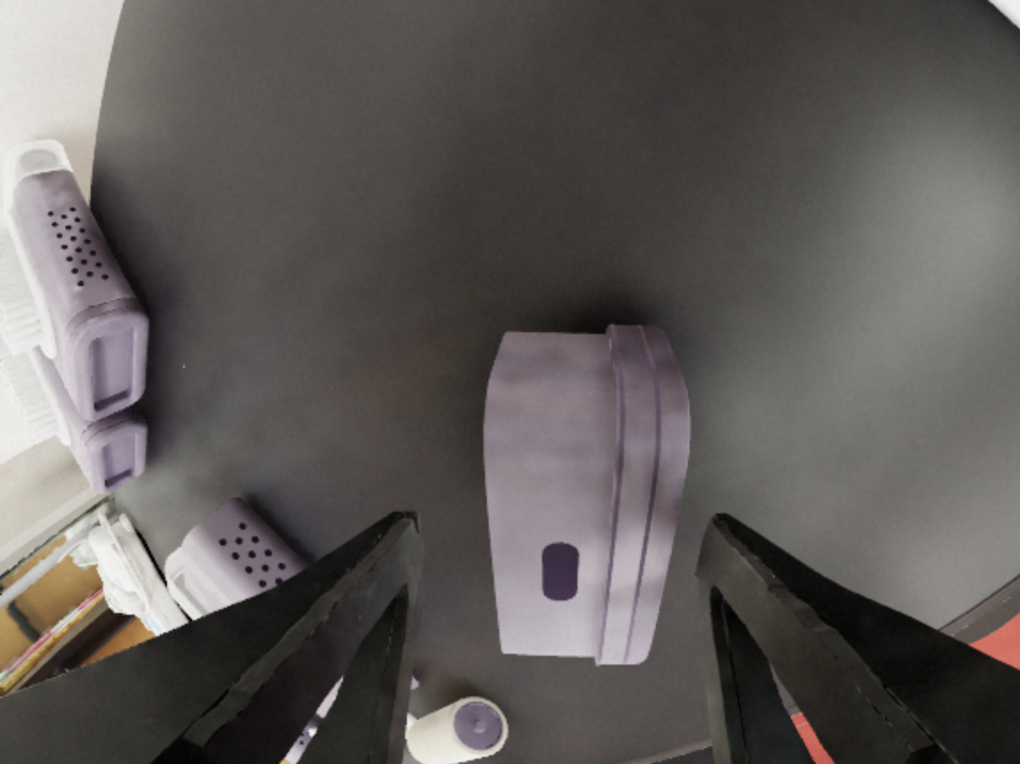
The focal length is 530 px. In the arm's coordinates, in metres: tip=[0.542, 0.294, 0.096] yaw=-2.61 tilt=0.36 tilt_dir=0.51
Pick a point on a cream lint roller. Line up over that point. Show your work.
Cream lint roller: at (443, 743)
Going straight down, the gripper lands at: (616, 442)
Gap right in the image ≈ -0.058 m
Gap up in the image ≈ -0.170 m
Image right, in the arm's axes = (cos(yaw), sin(yaw)) = (cos(-2.61), sin(-2.61)) = (-0.862, -0.507)
Image up, in the arm's axes = (-sin(yaw), cos(yaw)) = (0.507, -0.862)
Move = gap right × image right + gap up × image up = -0.058 × (-0.862, -0.507) + (-0.170) × (0.507, -0.862) = (-0.036, 0.176) m
Goal = tip + move = (0.542, 0.294) + (-0.036, 0.176) = (0.506, 0.470) m
Length of the move = √((-0.036)² + 0.176²) = 0.180 m
Lined up to begin with (within 0.02 m)? 0.180 ≥ 0.02, so no
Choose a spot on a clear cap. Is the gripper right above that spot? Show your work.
Clear cap: at (22, 157)
Going straight down, the gripper lands at: (616, 442)
Gap right in the image ≈ -0.319 m
Gap up in the image ≈ 0.093 m
Image right, in the arm's axes = (cos(yaw), sin(yaw)) = (cos(-2.61), sin(-2.61)) = (-0.862, -0.507)
Image up, in the arm's axes = (-sin(yaw), cos(yaw)) = (0.507, -0.862)
Move = gap right × image right + gap up × image up = -0.319 × (-0.862, -0.507) + 0.093 × (0.507, -0.862) = (0.322, 0.082) m
Goal = tip + move = (0.542, 0.294) + (0.322, 0.082) = (0.864, 0.376) m
Length of the move = √(0.322² + 0.082²) = 0.332 m
Lined up (within 0.02 m)? 0.332 ≥ 0.02, so no
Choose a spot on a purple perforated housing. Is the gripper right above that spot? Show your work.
Purple perforated housing: at (77, 249)
Going straight down, the gripper lands at: (616, 442)
Gap right in the image ≈ -0.256 m
Gap up in the image ≈ 0.039 m
Image right, in the arm's axes = (cos(yaw), sin(yaw)) = (cos(-2.61), sin(-2.61)) = (-0.862, -0.507)
Image up, in the arm's axes = (-sin(yaw), cos(yaw)) = (0.507, -0.862)
Move = gap right × image right + gap up × image up = -0.256 × (-0.862, -0.507) + 0.039 × (0.507, -0.862) = (0.240, 0.096) m
Goal = tip + move = (0.542, 0.294) + (0.240, 0.096) = (0.782, 0.390) m
Length of the move = √(0.240² + 0.096²) = 0.258 m
Lined up (within 0.02 m)? 0.258 ≥ 0.02, so no
